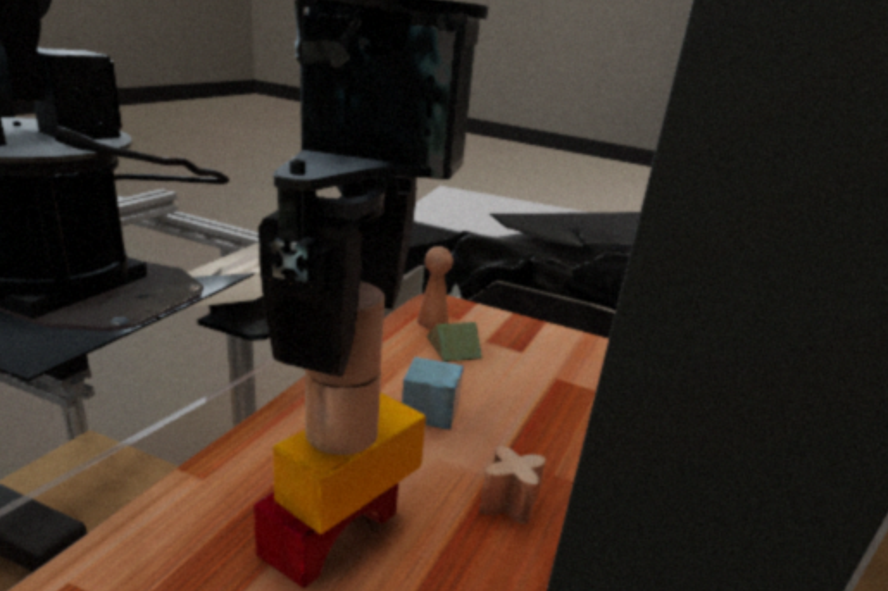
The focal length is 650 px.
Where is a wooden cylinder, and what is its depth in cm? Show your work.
Position in the image: (349, 424)
Edge pixels: (305, 412), (379, 412)
Size in pixels = 379 - 305 = 74 px
True size ≈ 2.8 cm
Distance = focal length * true size / size in pixels = 650 * 2.8 / 74 = 24.6 cm
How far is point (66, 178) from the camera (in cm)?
36.5
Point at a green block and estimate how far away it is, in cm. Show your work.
Position in the image: (444, 338)
Edge pixels: (431, 343), (479, 340)
Size in pixels = sqrt((479 - 431)^2 + (343 - 340)^2) = 48 px
True size ≈ 3.4 cm
Distance = focal length * true size / size in pixels = 650 * 3.4 / 48 = 46.0 cm
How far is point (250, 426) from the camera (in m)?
0.360
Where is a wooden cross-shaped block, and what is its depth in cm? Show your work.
Position in the image: (523, 474)
Edge pixels: (504, 513), (518, 455)
Size in pixels = sqrt((518 - 504)^2 + (513 - 455)^2) = 60 px
True size ≈ 2.9 cm
Distance = focal length * true size / size in pixels = 650 * 2.9 / 60 = 31.4 cm
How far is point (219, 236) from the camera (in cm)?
67.0
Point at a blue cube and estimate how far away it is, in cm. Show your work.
Position in the image: (428, 378)
Edge pixels: (403, 388), (460, 398)
Size in pixels = sqrt((460 - 403)^2 + (398 - 388)^2) = 58 px
True size ≈ 3.3 cm
Distance = focal length * true size / size in pixels = 650 * 3.3 / 58 = 37.0 cm
